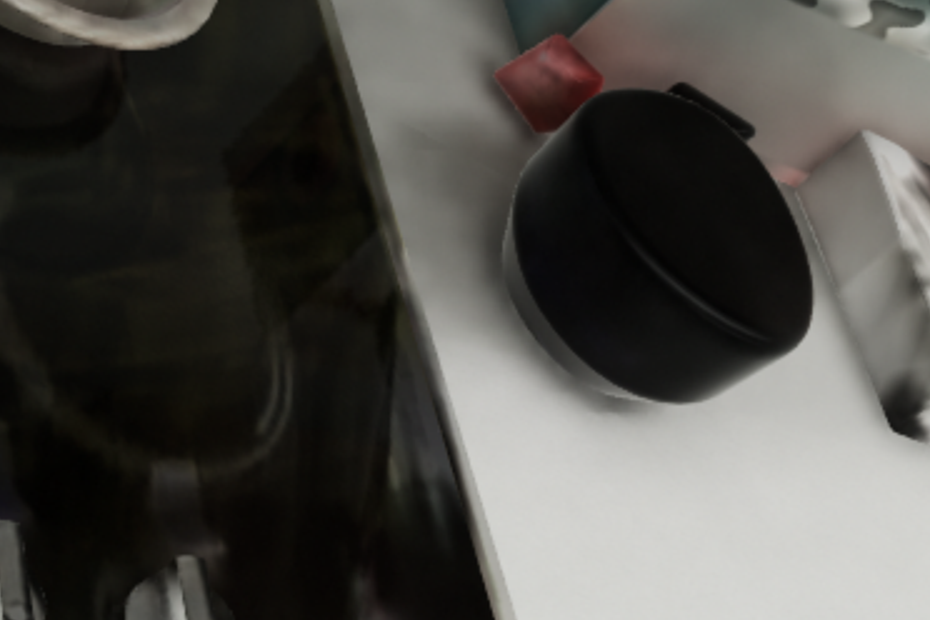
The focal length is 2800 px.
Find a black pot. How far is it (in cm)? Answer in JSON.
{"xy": [618, 236], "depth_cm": 116.6}
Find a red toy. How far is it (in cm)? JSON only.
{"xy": [548, 66], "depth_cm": 131.3}
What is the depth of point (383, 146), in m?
1.25
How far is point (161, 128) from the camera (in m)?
1.15
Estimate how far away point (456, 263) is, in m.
1.22
